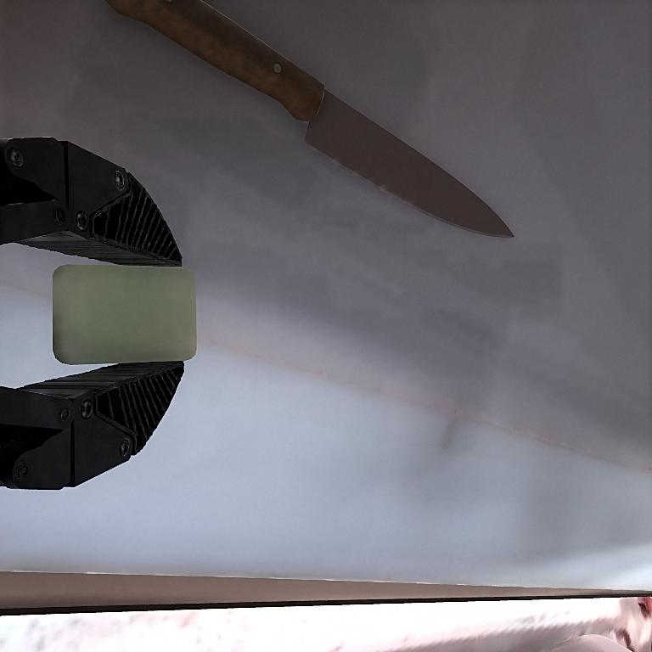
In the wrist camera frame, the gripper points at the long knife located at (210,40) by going up.
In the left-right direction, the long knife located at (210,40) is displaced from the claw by 10 millimetres right.
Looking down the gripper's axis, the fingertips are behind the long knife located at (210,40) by 43 millimetres.
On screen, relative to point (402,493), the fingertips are higher.
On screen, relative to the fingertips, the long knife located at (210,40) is higher.
